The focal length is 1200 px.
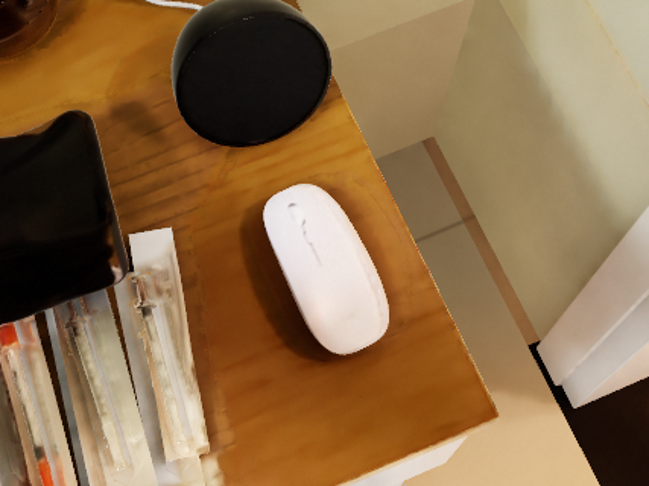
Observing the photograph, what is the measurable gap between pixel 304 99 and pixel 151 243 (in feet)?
0.448

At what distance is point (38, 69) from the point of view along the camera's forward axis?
81.1cm

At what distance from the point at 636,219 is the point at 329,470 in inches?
24.88

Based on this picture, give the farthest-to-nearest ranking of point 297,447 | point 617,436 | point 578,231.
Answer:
point 617,436 > point 578,231 > point 297,447

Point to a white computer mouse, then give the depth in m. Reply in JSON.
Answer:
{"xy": [322, 274], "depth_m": 0.739}

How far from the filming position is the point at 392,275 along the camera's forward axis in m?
0.772

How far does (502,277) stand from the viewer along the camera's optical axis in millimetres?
1724

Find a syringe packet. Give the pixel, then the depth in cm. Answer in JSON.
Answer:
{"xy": [154, 302], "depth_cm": 73.4}

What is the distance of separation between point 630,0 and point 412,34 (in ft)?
1.305

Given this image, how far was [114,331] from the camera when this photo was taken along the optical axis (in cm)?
72.8

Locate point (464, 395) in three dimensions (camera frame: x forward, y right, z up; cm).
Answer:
(74.8, 8.7, -9.5)

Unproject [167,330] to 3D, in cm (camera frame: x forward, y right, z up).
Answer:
(74.1, -9.6, -5.4)

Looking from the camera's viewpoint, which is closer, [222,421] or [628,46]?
[222,421]

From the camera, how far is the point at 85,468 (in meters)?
0.721

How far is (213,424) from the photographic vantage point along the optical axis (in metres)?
0.735

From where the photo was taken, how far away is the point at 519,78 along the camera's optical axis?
139.8 centimetres

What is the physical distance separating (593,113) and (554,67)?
0.079m

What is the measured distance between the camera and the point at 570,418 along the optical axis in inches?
65.29
